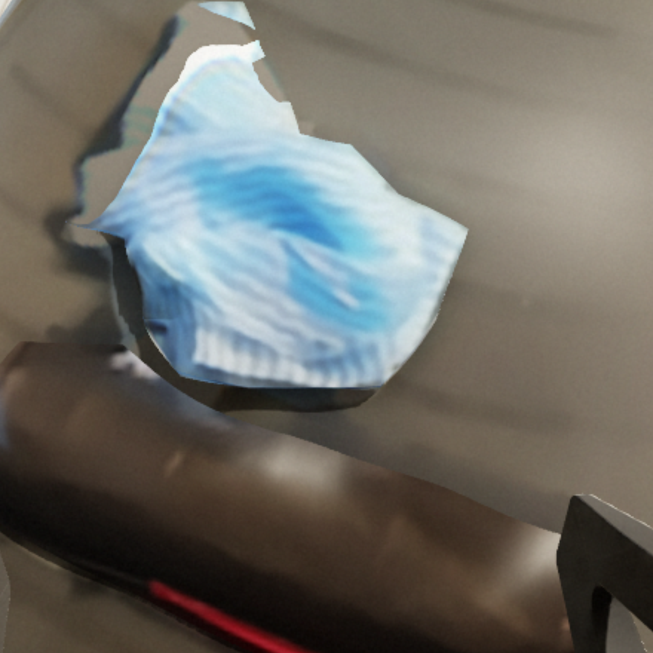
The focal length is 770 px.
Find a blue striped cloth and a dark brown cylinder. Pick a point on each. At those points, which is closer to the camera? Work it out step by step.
Blue striped cloth: at (319, 273), depth ≈ 26.6 cm
Dark brown cylinder: at (491, 622), depth ≈ 22.6 cm
Depths: 22.6 < 26.6
Closer to the camera: dark brown cylinder
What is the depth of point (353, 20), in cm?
32.1
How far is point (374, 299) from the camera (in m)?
0.267
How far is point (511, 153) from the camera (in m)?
0.300
